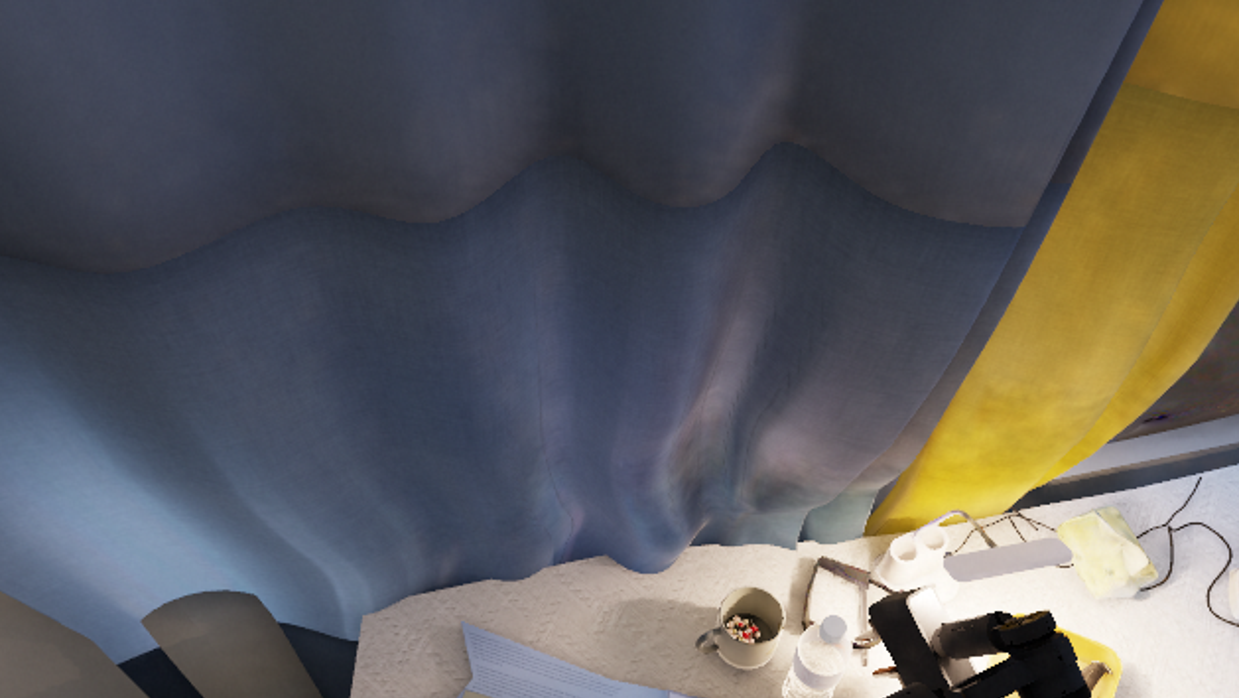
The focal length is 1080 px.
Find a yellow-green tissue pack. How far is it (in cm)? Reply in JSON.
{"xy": [1090, 541], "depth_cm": 153.0}
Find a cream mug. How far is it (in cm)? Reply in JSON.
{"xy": [729, 647], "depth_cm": 145.3}
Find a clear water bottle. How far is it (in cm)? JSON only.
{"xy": [810, 667], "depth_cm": 132.5}
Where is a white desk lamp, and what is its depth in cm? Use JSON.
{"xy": [924, 551], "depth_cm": 151.0}
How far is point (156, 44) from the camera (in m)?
0.683
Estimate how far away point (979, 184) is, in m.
0.790
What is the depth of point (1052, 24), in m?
0.668
